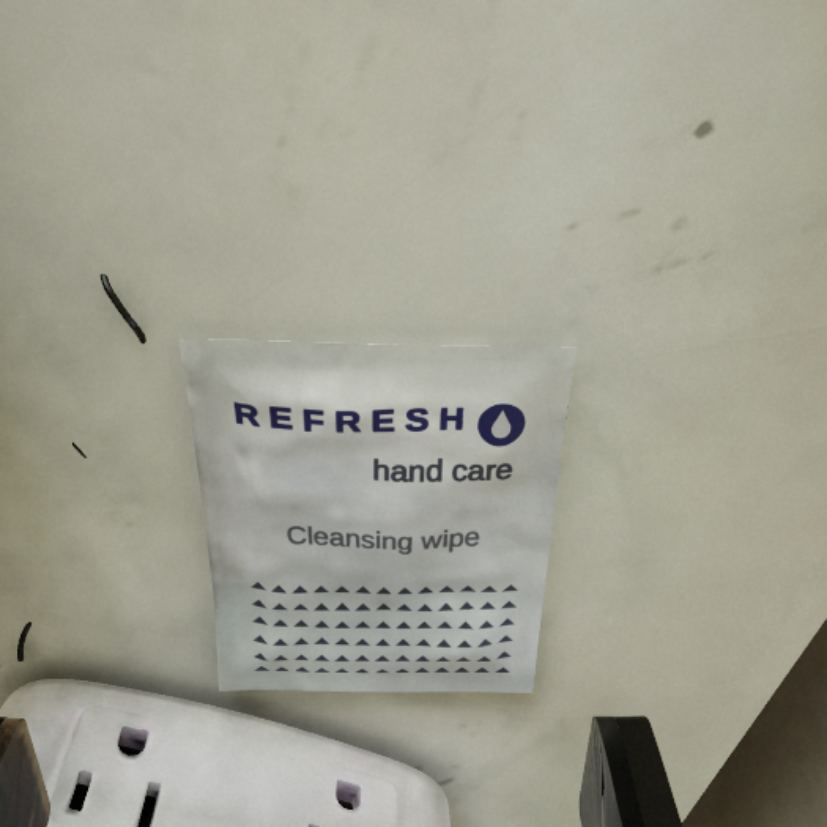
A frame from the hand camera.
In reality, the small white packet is 6cm wide.
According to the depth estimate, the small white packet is 16cm from the camera.
